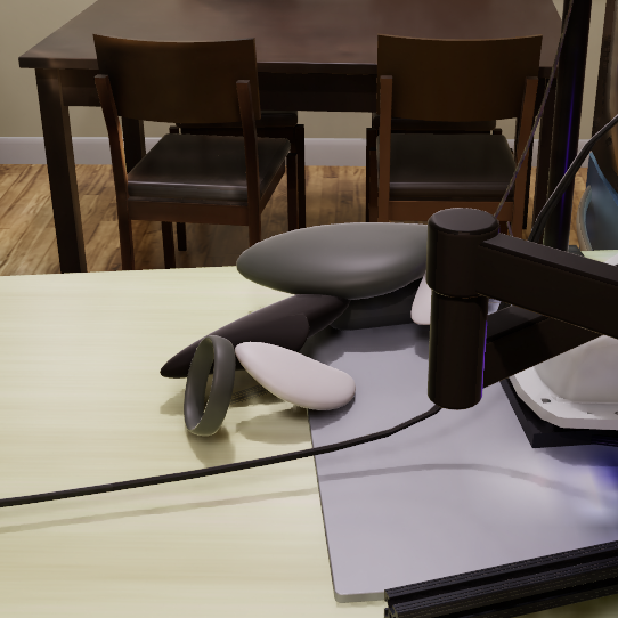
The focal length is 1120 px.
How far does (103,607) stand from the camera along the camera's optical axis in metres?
0.732

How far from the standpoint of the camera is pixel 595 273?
337 mm

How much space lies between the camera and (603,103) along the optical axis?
2.198 meters

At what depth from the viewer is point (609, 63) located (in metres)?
2.150

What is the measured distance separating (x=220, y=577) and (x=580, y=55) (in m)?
0.643

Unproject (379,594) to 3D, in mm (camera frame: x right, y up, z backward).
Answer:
(46, -187, -729)

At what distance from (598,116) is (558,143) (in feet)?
3.883

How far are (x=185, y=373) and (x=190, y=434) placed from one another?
0.057 metres

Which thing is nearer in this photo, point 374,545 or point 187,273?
point 374,545

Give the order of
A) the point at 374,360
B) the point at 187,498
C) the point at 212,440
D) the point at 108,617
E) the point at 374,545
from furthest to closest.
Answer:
1. the point at 374,360
2. the point at 212,440
3. the point at 187,498
4. the point at 374,545
5. the point at 108,617

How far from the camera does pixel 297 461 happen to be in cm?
88.1

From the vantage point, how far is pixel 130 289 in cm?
117.5

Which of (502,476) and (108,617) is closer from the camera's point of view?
(108,617)

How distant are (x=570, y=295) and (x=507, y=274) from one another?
0.075 feet

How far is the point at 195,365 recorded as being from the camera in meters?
0.940

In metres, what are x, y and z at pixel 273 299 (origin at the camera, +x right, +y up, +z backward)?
(-0.037, 0.010, -1.148)

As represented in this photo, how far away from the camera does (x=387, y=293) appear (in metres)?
1.051

